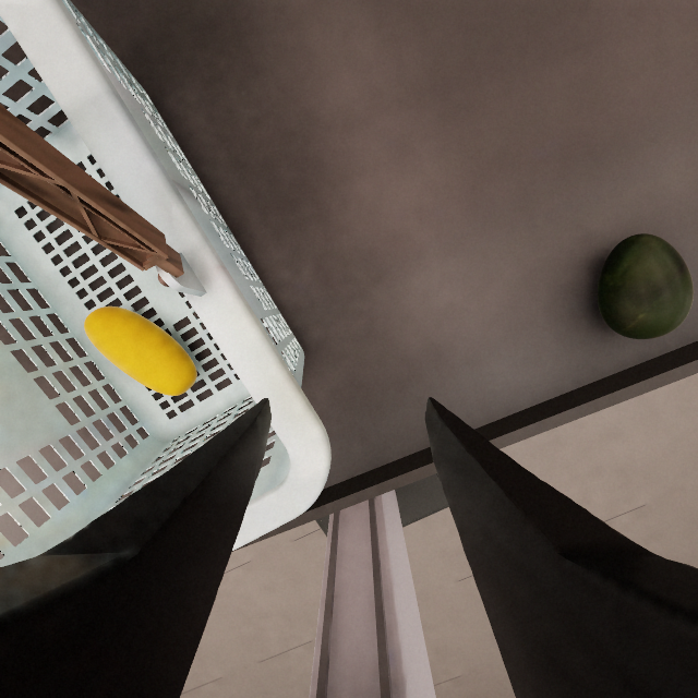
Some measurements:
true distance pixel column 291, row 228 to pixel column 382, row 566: 64.9 cm.
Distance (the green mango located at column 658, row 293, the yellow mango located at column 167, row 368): 46.6 cm.
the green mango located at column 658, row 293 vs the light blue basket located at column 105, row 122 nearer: The light blue basket.
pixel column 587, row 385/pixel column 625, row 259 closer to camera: Pixel column 625, row 259.
